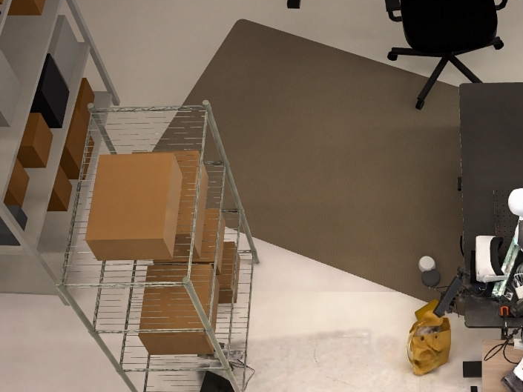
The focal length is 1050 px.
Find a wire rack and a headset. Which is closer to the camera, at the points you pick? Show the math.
Wire rack: at (150, 217), depth ≈ 362.0 cm
Headset: at (487, 273), depth ≈ 412.5 cm
Comparison: 362.0 < 412.5
Closer: wire rack
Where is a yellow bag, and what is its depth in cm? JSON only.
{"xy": [430, 336], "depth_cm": 469.7}
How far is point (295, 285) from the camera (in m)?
5.105
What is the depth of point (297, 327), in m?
4.988
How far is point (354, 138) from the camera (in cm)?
554.2
